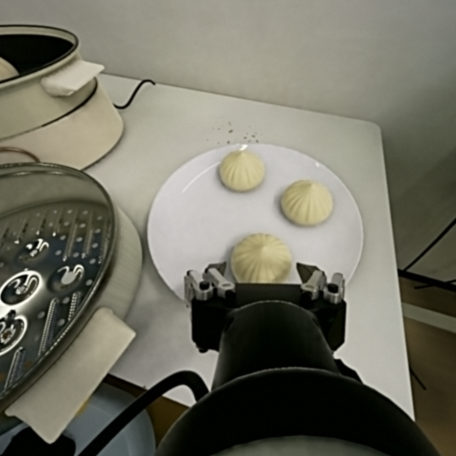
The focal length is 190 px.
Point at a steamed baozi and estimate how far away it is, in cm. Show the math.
Pixel: (259, 256)
Endpoints: (231, 257), (290, 258)
Span in the image = sqrt((290 - 231)**2 + (258 - 257)**2) = 59 px
True span ~ 7.3 cm
Depth = focal length * true span / span in the image = 190 * 7.3 / 59 = 23.5 cm
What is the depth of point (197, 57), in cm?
47.6
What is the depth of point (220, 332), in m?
0.097
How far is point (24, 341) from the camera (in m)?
0.211
